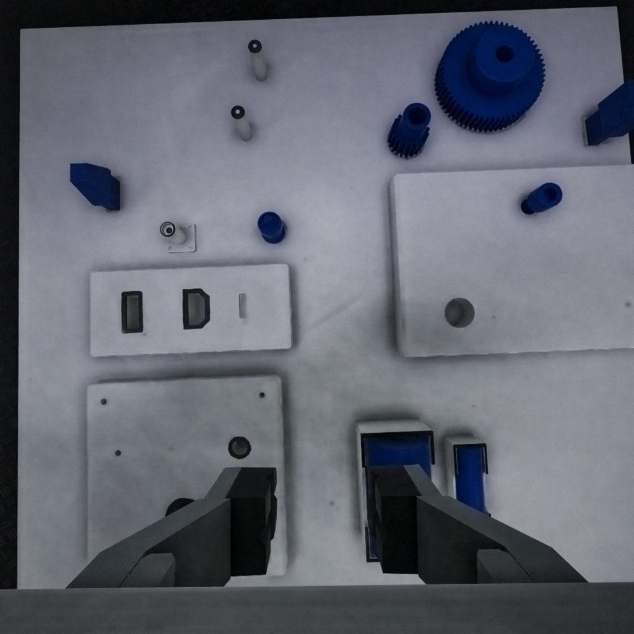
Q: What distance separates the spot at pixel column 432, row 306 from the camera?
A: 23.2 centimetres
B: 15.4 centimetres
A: B
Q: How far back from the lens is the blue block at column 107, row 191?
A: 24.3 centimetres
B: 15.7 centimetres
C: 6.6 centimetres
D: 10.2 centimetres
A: B
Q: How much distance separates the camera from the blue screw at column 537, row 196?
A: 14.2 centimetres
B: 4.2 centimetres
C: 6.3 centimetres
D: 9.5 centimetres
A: A
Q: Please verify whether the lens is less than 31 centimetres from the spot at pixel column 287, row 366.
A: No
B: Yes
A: B
